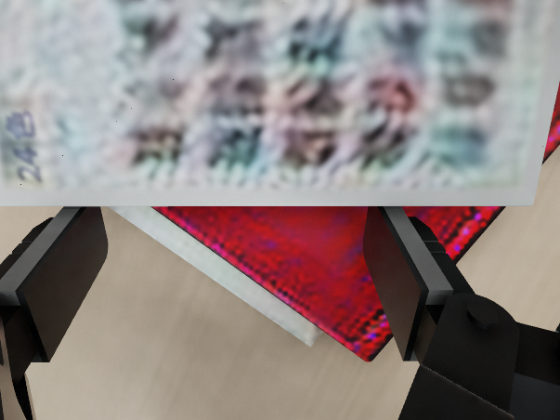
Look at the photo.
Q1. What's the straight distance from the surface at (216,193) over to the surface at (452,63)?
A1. About 67 mm apart.

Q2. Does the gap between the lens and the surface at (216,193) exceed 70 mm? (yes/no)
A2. Yes

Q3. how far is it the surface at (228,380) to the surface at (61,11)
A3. Approximately 153 mm.

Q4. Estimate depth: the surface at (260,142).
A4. It's roughly 91 mm from the lens.

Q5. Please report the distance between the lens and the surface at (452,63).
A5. It's roughly 86 mm from the lens.

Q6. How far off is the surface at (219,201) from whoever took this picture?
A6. The depth is 97 mm.

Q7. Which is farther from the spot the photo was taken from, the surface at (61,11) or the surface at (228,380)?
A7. the surface at (228,380)

